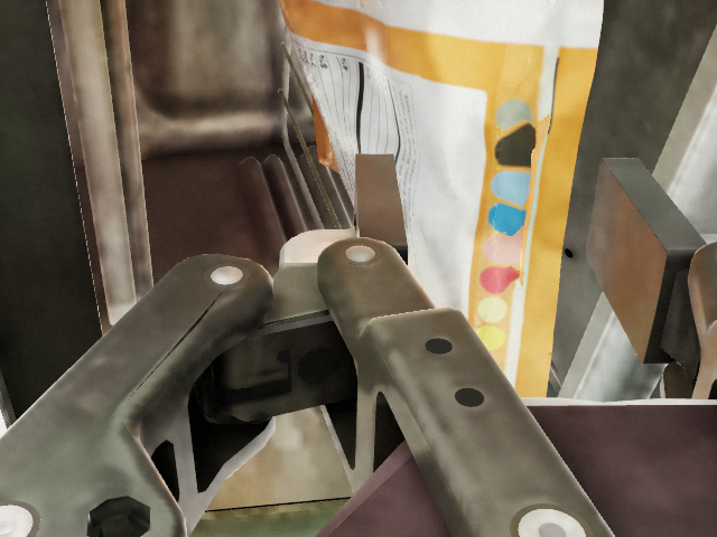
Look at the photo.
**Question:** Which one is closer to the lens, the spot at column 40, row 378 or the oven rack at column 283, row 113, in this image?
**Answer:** the spot at column 40, row 378

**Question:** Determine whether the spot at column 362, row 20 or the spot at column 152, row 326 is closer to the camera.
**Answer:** the spot at column 152, row 326

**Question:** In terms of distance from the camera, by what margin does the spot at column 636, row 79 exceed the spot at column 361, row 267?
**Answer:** 13.6 cm

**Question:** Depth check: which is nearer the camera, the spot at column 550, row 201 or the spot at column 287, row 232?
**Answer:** the spot at column 550, row 201

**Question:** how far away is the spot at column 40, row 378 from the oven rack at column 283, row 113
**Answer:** 21.6 cm

